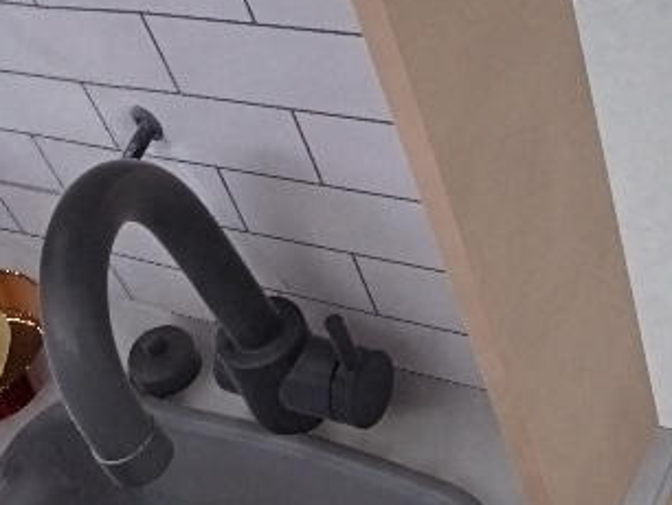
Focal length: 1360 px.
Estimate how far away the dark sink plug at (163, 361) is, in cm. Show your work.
Physical span ≈ 3.1 cm
Edges: (134, 378), (195, 343)
Span in the image = sqrt((195 - 134)^2 + (378 - 343)^2) = 70 px
Depth = focal length * physical span / span in the image = 1360 * 3.1 / 70 = 60.2 cm
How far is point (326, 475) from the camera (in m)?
0.557
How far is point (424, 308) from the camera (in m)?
0.530
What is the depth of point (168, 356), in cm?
60.1
